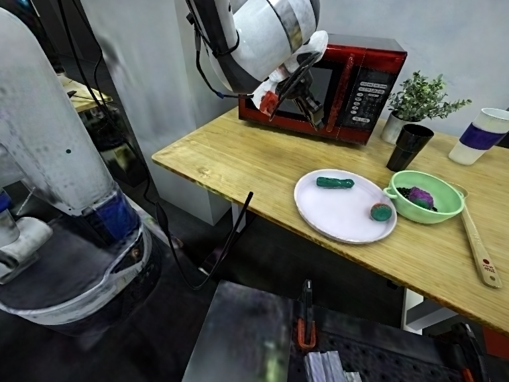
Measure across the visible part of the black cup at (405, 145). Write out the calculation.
True span ≈ 7.1 cm
Edge pixels: (397, 138), (416, 155)
Span in pixels = √((416 - 397)² + (155 - 138)²) = 25 px
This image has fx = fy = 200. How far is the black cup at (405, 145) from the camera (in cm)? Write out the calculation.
Depth = focal length × true span / span in pixels = 200 × 7.1 / 25 = 56.8 cm
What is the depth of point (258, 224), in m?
1.50
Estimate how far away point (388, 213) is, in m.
0.47
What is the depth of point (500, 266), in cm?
42.4
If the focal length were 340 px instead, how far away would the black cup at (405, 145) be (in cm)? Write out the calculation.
Depth = focal length × true span / span in pixels = 340 × 7.1 / 25 = 96.6 cm
